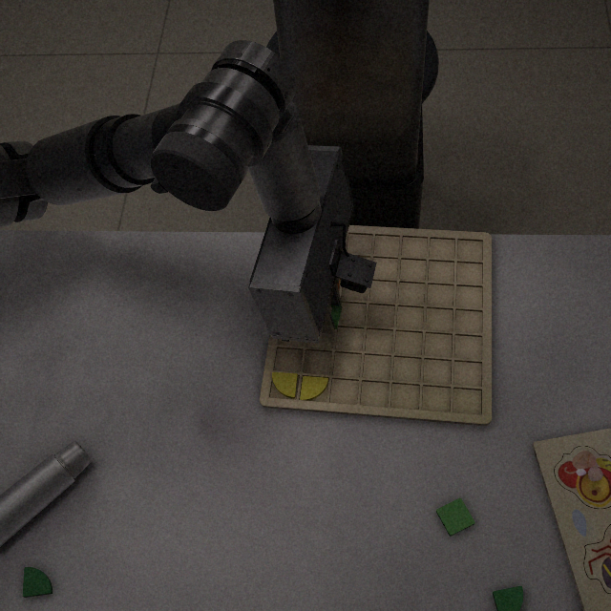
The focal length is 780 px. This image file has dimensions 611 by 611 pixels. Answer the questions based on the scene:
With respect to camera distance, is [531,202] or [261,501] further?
[531,202]

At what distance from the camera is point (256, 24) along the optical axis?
7.060ft

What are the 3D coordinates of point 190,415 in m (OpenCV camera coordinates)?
(-0.113, 0.109, 0.770)

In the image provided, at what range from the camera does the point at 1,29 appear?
2.219 m

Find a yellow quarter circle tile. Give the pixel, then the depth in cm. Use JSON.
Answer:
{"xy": [288, 390], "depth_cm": 76.7}

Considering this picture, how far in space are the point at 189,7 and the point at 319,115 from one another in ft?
5.139

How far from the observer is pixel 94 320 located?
2.736 ft

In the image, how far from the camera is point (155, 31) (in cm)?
216.6

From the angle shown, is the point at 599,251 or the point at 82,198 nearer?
the point at 82,198

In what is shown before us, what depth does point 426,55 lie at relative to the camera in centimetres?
139.1

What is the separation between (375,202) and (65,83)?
1.445 m

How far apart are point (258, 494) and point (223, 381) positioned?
122mm

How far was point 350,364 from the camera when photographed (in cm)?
78.1

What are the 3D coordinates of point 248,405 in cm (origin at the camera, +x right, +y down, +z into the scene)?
(-5.6, 9.8, 77.1)

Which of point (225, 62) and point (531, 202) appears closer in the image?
point (225, 62)

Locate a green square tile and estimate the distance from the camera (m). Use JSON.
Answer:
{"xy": [458, 518], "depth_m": 0.696}

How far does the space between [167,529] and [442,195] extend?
1.267 metres

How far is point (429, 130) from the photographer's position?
1912mm

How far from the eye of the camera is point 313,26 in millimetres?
723

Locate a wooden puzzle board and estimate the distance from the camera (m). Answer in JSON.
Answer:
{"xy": [584, 525], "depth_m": 0.684}

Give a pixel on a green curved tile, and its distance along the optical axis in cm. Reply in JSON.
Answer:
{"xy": [31, 587], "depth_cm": 69.2}
